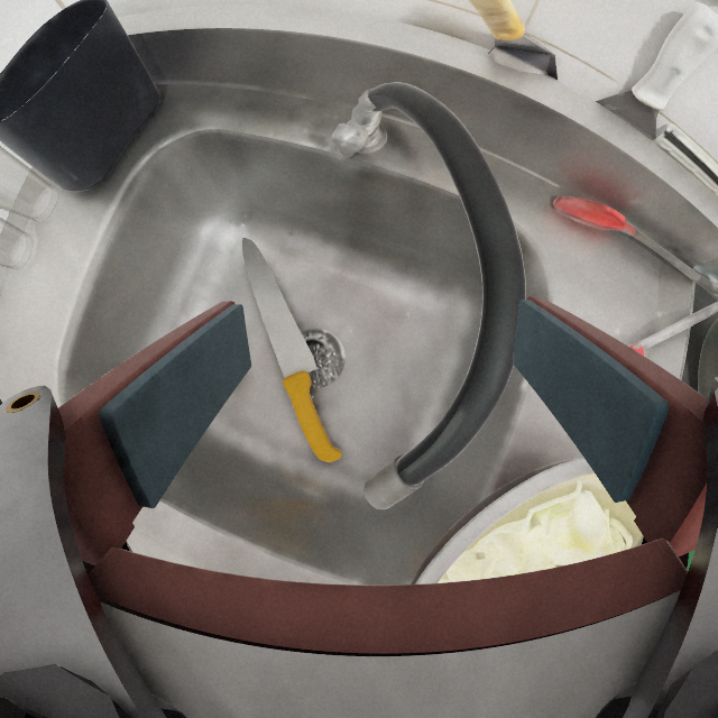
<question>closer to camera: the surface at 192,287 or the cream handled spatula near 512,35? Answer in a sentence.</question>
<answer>The cream handled spatula near 512,35 is closest.</answer>
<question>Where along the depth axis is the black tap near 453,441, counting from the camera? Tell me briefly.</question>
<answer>Somewhere near 193 mm.</answer>
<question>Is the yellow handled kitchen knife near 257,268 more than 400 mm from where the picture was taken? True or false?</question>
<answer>true</answer>
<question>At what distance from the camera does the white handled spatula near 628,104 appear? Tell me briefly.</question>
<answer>Close to 204 mm.</answer>
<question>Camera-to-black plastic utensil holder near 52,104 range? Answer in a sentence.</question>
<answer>Its depth is about 197 mm.</answer>
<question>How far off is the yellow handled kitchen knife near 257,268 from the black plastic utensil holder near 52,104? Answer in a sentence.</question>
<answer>I get 405 mm.</answer>
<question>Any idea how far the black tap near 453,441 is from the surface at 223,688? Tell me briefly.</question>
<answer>Roughly 193 mm in a straight line.</answer>
